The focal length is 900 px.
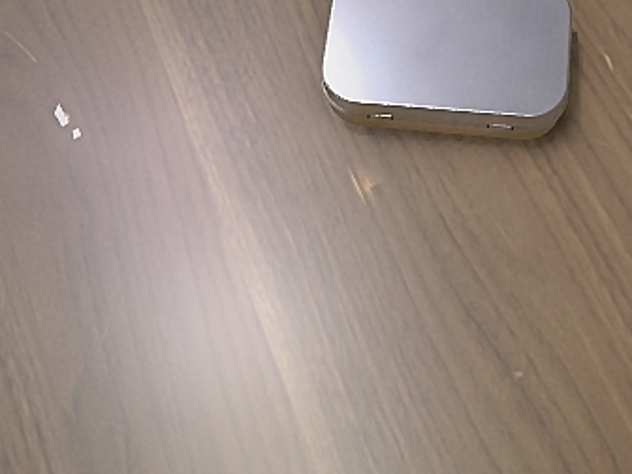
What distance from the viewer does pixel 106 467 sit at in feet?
1.09

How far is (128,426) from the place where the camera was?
0.34 metres

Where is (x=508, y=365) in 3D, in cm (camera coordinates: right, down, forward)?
(7.0, 4.7, 32.6)

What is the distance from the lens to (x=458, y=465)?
0.32 meters

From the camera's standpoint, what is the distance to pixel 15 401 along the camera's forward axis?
344 mm

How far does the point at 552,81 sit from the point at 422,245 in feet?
0.26

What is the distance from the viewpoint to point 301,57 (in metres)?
0.37

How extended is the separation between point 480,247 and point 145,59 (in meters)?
0.16

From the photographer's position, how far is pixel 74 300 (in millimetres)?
352

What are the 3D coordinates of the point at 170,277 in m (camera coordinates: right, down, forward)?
(-0.055, 0.015, 0.351)

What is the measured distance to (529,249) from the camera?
33.7 cm

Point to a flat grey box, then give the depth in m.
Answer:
(482,53), 0.337 m

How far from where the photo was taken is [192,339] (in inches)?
13.49

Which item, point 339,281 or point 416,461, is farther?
point 339,281

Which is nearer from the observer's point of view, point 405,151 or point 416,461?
point 416,461

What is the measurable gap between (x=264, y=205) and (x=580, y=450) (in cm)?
14.8

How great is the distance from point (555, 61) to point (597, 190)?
5.3 centimetres
